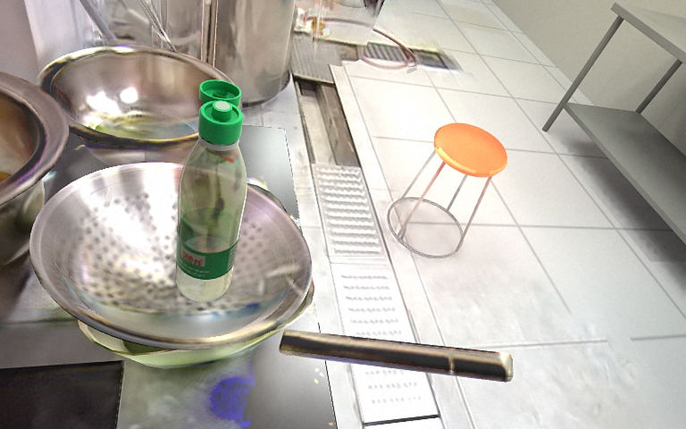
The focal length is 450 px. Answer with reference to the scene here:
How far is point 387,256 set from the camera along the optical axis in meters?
1.782

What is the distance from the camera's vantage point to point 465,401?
1430mm

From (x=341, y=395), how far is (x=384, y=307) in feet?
1.202

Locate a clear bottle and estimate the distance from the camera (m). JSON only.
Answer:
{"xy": [217, 235], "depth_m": 0.423}

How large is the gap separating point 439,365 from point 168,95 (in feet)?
2.100

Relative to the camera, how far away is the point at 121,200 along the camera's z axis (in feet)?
1.649

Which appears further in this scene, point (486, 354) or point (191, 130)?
point (191, 130)

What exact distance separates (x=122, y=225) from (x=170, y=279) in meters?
0.079

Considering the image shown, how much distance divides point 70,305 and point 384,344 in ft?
0.867

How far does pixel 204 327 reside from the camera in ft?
1.534

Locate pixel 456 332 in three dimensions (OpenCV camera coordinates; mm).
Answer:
(405, 418, 1610)

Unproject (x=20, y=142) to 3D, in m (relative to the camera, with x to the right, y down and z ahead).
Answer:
(-0.398, -0.089, 0.560)

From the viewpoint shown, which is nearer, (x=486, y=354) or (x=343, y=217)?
(x=486, y=354)

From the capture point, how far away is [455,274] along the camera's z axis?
1805 millimetres

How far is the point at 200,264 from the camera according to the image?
45.0 cm

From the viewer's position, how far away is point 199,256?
0.440 metres

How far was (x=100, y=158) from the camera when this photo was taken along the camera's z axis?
2.138ft

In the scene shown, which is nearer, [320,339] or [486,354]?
[486,354]
